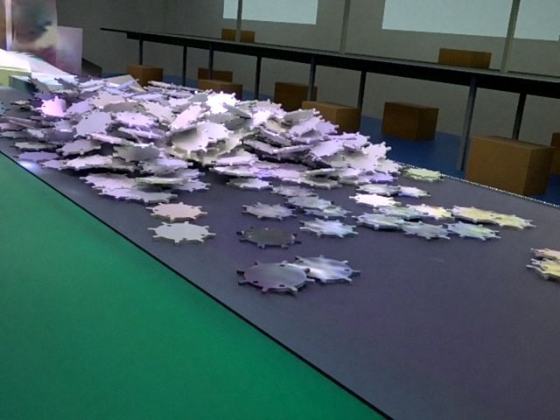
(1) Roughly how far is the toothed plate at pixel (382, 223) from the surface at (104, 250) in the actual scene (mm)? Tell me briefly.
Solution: It's about 202 mm.
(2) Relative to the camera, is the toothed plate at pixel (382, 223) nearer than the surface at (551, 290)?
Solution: no
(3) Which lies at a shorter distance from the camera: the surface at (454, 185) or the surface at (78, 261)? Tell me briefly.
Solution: Going with the surface at (78, 261).
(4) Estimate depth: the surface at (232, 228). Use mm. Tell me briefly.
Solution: Estimated at 434 mm.
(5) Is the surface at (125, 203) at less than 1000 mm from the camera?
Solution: yes
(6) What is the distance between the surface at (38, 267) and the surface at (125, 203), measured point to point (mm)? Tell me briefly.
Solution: About 133 mm, straight-line.
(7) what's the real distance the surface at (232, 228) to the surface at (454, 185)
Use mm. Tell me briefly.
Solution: About 298 mm, straight-line.
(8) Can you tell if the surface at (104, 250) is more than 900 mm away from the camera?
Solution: no
